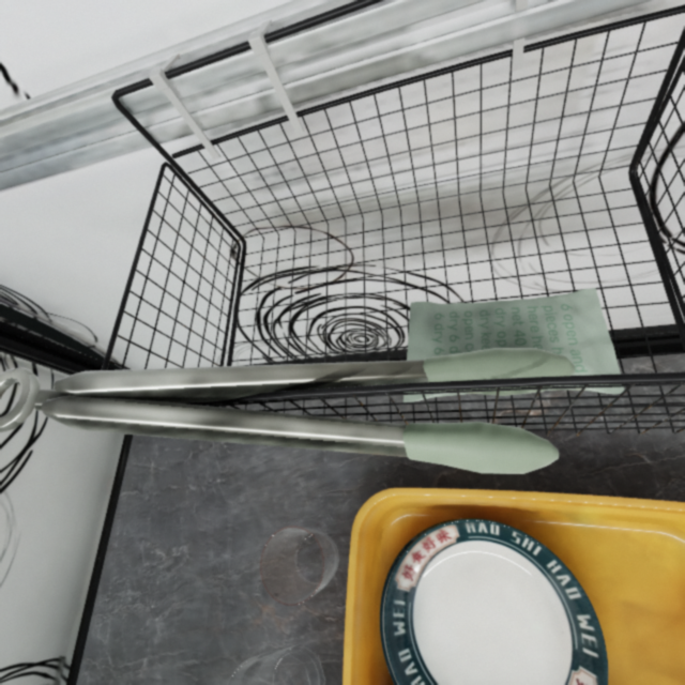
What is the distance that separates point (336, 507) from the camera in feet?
1.655

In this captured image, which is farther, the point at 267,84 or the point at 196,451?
the point at 196,451

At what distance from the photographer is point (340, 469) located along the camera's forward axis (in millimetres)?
522

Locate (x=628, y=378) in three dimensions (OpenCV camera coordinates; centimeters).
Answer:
(8.6, 1.1, 12.0)

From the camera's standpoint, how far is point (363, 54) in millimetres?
185

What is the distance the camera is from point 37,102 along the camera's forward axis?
22.7cm

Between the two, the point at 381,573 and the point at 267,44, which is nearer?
the point at 267,44

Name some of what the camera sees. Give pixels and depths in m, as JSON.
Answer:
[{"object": "clear cup", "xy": [303, 572], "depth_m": 0.482}, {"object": "long utensil", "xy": [517, 448], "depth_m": 0.150}, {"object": "black wire basket", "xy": [259, 49], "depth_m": 0.174}]

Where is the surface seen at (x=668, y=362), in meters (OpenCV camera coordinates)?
(0.372, 0.023, 0.455)

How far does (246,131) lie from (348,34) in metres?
0.076

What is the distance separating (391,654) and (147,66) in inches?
20.22

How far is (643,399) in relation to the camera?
448mm

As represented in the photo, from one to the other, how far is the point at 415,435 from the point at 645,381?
0.074 meters

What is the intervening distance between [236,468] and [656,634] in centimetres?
49.4

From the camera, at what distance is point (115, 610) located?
54.1 centimetres

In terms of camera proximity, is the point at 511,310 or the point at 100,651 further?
the point at 100,651

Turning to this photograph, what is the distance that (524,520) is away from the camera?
1.426ft

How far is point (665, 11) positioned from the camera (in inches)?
6.55
